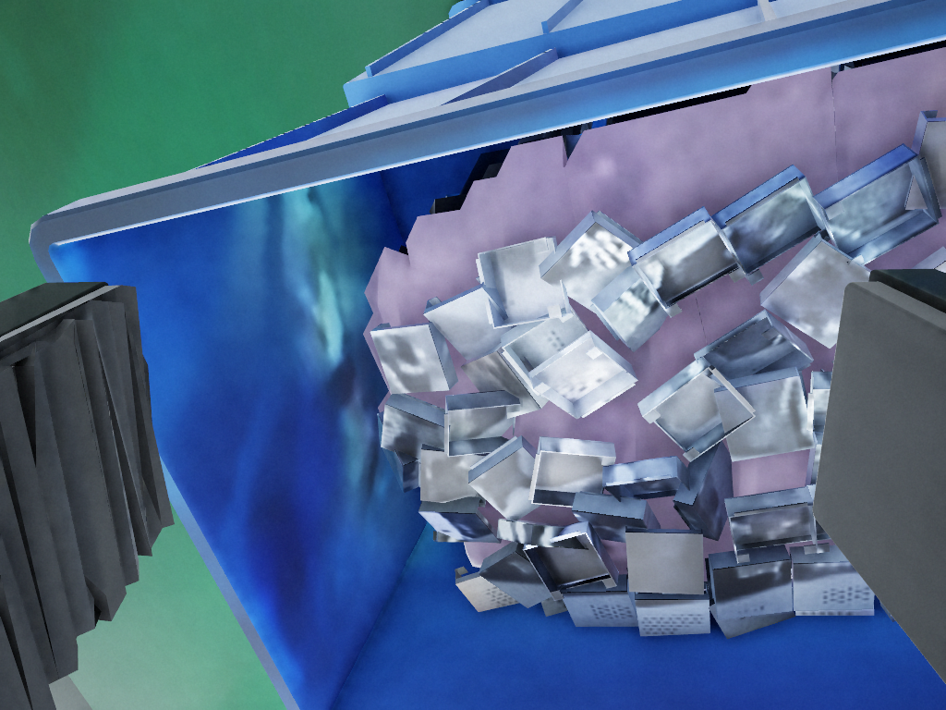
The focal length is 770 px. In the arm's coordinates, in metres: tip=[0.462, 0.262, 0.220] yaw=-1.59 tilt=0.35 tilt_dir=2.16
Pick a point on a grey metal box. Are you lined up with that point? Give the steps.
Grey metal box: pixel (411, 347)
Going straight down, the gripper lands at: (651, 75)
Gap right in the image ≈ -0.131 m
Gap up in the image ≈ -0.176 m
Image right, in the arm's axes = (cos(yaw), sin(yaw)) = (cos(-1.59), sin(-1.59)) = (-0.019, -1.000)
Image up, in the arm's axes = (-sin(yaw), cos(yaw)) = (1.000, -0.019)
Move = gap right × image right + gap up × image up = -0.131 × (-0.019, -1.000) + (-0.176) × (1.000, -0.019) = (-0.174, 0.134) m
Target = tip + move = (0.462, 0.262) + (-0.174, 0.134) = (0.288, 0.396) m
Length of the move = √((-0.174)² + 0.134²) = 0.220 m
Lined up (within 0.02 m)? 0.220 ≥ 0.02, so no
